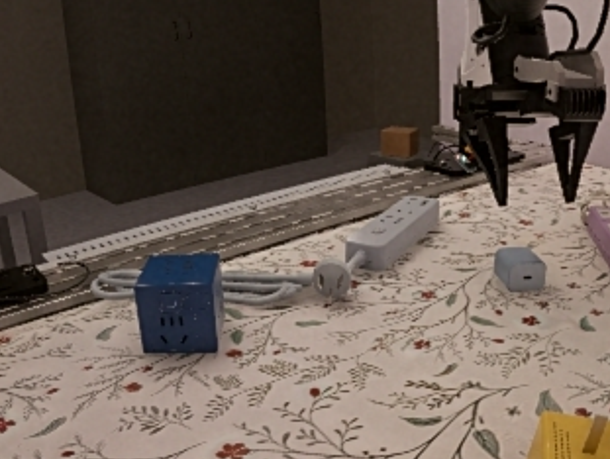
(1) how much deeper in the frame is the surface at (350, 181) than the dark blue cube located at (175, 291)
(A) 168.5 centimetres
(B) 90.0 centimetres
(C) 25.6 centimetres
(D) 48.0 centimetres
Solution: (D) 48.0 centimetres
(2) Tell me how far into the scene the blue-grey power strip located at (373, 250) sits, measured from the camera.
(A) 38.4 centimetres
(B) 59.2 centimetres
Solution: (B) 59.2 centimetres
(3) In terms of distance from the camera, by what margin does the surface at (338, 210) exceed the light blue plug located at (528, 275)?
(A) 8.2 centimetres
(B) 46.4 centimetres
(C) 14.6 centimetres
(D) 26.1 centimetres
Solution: (D) 26.1 centimetres
